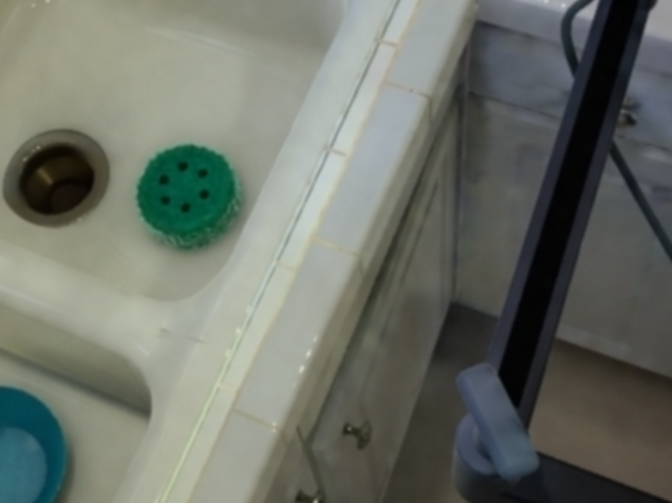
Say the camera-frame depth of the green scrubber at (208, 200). 1.26 m.
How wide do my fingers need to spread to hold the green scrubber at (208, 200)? 0.10 m.
